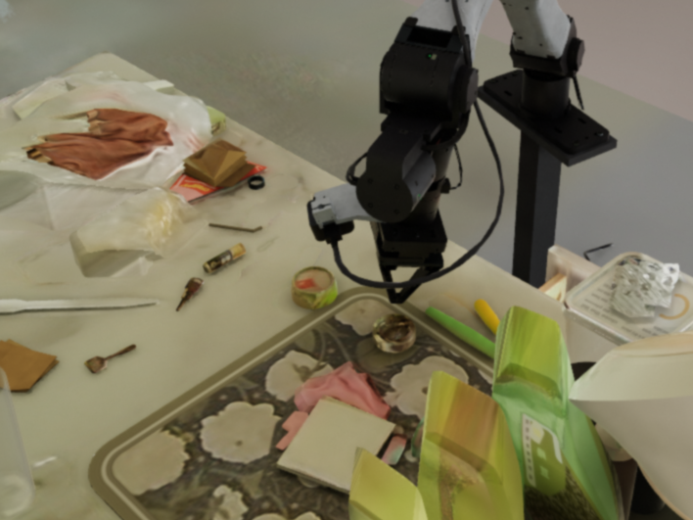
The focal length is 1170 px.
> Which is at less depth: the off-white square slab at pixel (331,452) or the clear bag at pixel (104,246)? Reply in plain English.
The off-white square slab is closer to the camera.
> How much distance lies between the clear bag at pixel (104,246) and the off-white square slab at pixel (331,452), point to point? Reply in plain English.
Around 39.7 cm.
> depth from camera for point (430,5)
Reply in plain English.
Roughly 110.2 cm from the viewpoint.
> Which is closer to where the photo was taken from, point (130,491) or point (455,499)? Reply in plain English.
Point (455,499) is the nearer one.
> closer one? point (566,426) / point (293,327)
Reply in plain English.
It's point (566,426).
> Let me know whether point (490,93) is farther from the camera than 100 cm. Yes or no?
Yes
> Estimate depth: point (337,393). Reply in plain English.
It's about 119.4 cm away.
